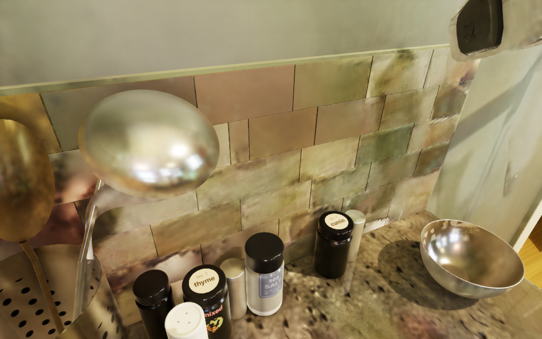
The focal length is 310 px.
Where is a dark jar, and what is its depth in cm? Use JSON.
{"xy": [337, 236], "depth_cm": 39.3}
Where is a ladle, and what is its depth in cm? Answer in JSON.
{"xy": [124, 140], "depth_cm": 17.3}
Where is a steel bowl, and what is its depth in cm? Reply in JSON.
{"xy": [463, 253], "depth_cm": 46.3}
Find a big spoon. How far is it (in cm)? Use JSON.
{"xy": [31, 164], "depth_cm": 21.6}
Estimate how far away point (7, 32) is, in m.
0.208
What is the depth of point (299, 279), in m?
0.437
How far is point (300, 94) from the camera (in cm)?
32.7
